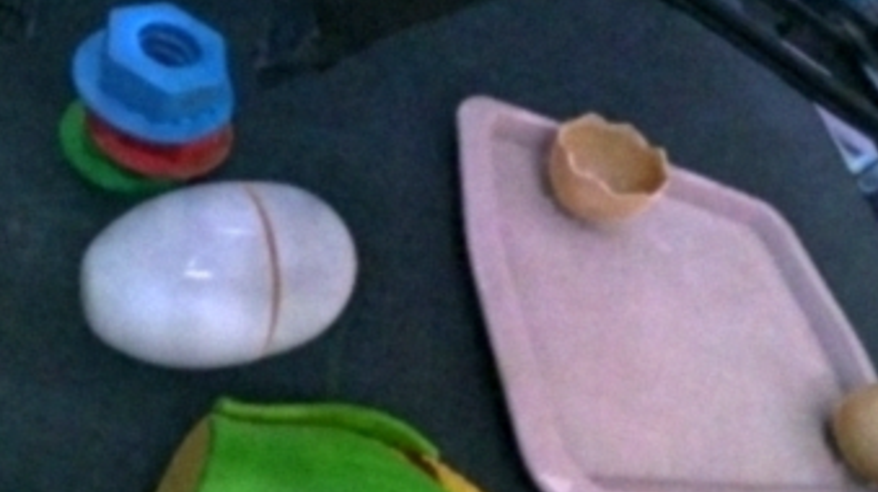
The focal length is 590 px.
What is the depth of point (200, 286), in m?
0.106
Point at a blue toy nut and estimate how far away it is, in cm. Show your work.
Location: (133, 99)
Endpoints: (72, 73), (227, 73)
Span in pixels = 227 − 72 = 155 px
Actual span ≈ 3.1 cm
Distance from the camera = focal length × actual span ÷ span in pixels = 590 × 3.1 ÷ 155 = 11.8 cm
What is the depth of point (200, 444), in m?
0.100
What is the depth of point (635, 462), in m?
0.181
